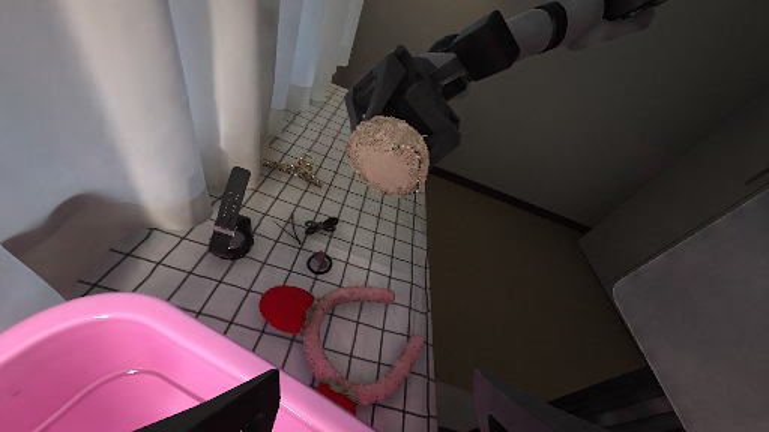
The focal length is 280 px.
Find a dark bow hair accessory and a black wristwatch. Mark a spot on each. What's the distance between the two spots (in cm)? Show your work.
Dark bow hair accessory: pixel (329, 221), depth ≈ 51.4 cm
Black wristwatch: pixel (226, 245), depth ≈ 36.7 cm
Gap in the image plane ≈ 11.1 cm
Depth gap = 51.4 − 36.7 = 14.7 cm
Distance = √(gap in the image plane² + depth gap²) = √(11.1² + 14.7²) = 18.4 cm
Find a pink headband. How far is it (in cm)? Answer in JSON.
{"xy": [292, 303], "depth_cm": 34.6}
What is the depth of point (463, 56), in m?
0.248
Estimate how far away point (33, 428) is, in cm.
15.5
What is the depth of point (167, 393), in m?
0.207
